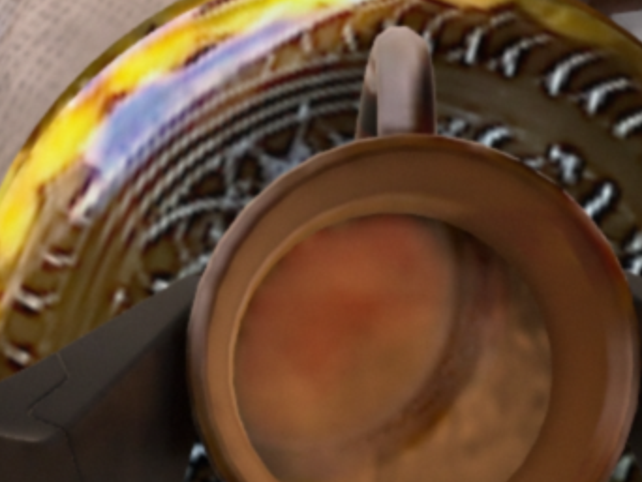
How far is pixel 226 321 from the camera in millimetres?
100

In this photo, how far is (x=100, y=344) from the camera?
81mm

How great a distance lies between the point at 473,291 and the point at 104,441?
0.071 meters

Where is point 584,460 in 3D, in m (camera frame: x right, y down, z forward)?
(0.037, 0.032, 0.090)

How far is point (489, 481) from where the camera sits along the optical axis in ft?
0.361

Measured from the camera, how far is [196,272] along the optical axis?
0.165 meters

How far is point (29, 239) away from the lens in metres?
0.152

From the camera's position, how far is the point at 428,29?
16.6 cm

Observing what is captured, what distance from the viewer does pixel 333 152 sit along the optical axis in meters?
0.095

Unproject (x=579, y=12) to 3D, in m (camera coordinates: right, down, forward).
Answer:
(0.063, -0.055, 0.153)

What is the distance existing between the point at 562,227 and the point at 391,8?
0.288ft

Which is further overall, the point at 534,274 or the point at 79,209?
the point at 79,209

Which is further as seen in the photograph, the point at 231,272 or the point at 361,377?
the point at 361,377

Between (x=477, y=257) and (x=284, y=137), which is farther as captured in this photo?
(x=284, y=137)

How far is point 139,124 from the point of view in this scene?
0.164m
